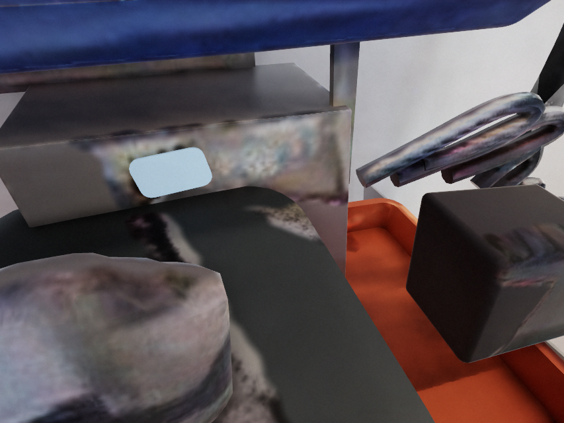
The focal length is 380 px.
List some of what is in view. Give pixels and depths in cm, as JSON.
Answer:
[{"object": "black box", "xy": [477, 302], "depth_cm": 18.0}, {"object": "coiled cords", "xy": [481, 158], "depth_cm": 23.0}]

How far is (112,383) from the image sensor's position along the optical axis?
3.30 inches

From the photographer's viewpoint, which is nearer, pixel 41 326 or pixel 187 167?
pixel 41 326

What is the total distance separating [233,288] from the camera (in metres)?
0.142

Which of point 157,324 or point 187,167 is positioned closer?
point 157,324

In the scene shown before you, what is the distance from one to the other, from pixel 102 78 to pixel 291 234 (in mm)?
145

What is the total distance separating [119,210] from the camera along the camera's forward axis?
0.173 m

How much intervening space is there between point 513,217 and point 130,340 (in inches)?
7.34

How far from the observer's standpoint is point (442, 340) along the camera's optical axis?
268 mm

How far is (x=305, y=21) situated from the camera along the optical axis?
4.43 inches

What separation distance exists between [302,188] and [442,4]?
103mm

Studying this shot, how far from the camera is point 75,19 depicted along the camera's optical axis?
95 millimetres

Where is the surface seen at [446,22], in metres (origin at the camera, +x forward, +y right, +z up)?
(0.128, 0.055, 0.064)

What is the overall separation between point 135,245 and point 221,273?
1.62 inches

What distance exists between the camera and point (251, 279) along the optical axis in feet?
0.475

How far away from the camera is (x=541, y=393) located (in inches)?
9.22

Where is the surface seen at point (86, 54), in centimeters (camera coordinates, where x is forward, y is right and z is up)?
(10.8, -5.7, 4.6)

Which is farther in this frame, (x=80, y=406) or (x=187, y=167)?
(x=187, y=167)
